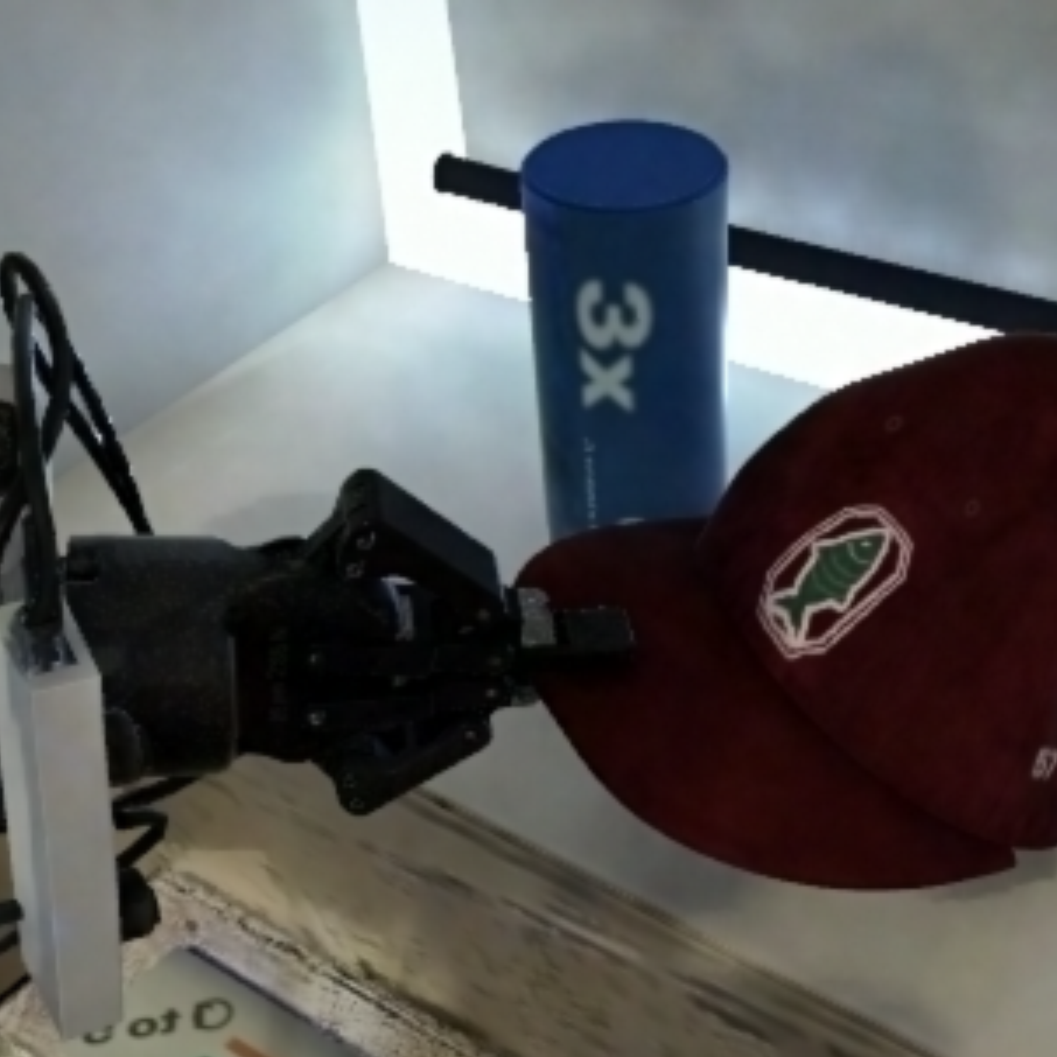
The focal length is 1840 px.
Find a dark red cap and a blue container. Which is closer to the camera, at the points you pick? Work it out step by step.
Dark red cap: pixel (841, 642), depth ≈ 60.7 cm
Blue container: pixel (652, 460), depth ≈ 71.7 cm
Depths: 60.7 < 71.7
Closer to the camera: dark red cap
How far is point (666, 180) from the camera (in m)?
0.668
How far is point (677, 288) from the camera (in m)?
0.674
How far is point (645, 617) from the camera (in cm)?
61.9
